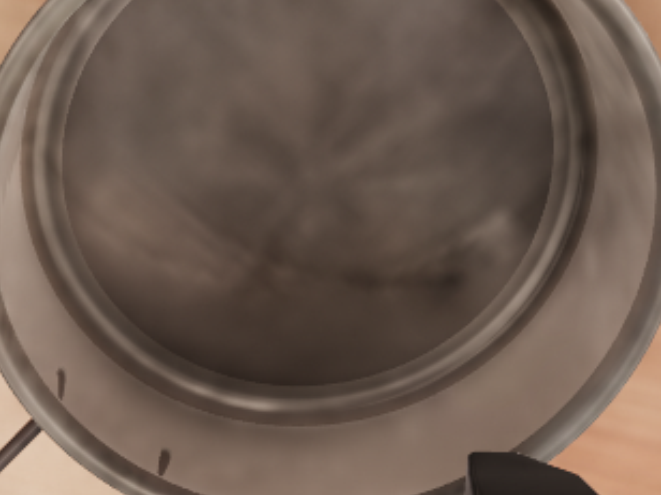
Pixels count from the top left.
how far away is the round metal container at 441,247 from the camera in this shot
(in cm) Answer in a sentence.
It's roughly 19 cm from the lens.
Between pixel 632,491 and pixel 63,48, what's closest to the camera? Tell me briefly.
Going with pixel 63,48.
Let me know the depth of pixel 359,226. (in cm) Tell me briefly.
Somewhere near 19 cm.
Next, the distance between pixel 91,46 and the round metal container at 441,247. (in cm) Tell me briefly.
Around 6 cm.
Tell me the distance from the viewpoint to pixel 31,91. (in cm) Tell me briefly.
17 cm from the camera.
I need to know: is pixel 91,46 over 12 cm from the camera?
yes
